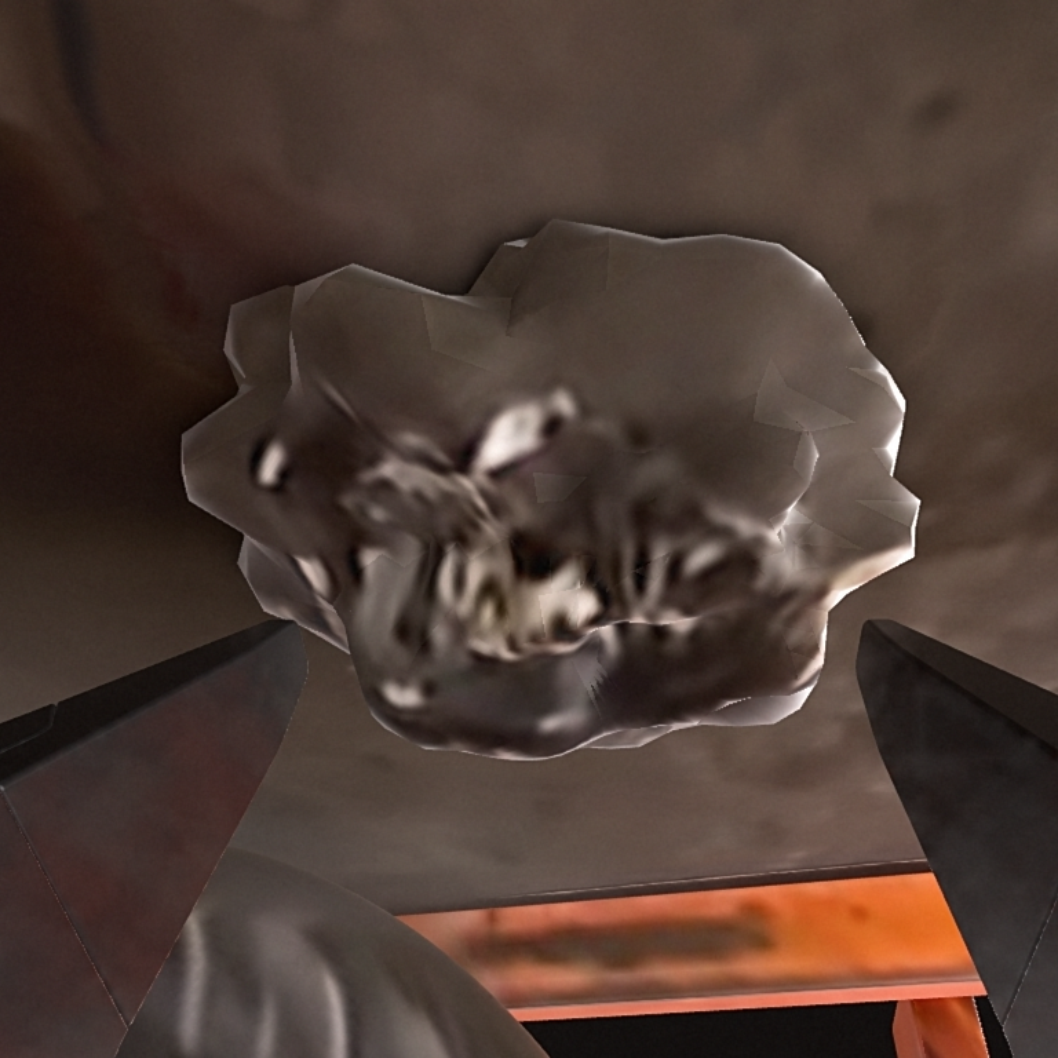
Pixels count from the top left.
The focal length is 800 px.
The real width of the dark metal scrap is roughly 10.4 centimeters.
